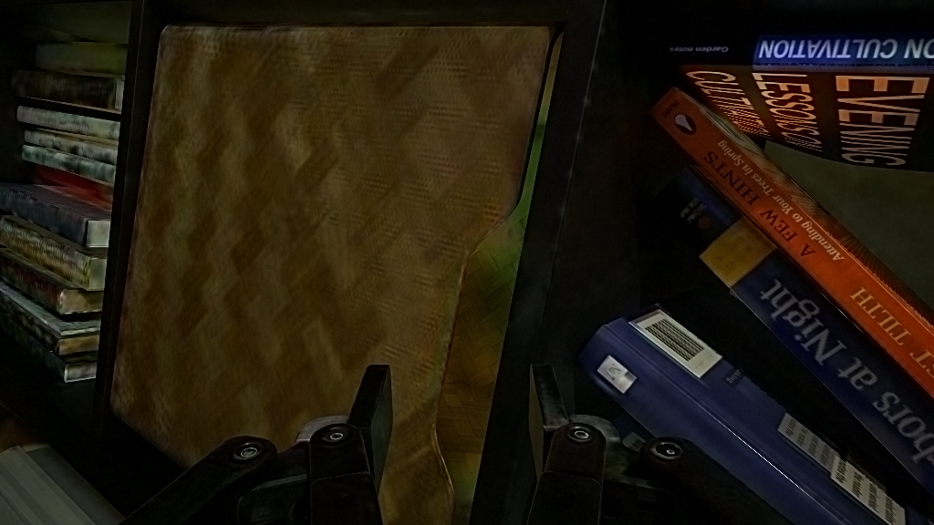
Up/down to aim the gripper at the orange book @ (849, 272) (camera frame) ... Up
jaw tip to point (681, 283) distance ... 26.8 centimeters
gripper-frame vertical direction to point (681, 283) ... Down
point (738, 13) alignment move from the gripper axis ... Right 11.1 centimeters and up 12.1 centimeters
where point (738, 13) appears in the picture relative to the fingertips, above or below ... Above
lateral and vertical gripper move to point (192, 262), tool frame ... Left 18.1 centimeters and down 1.7 centimeters
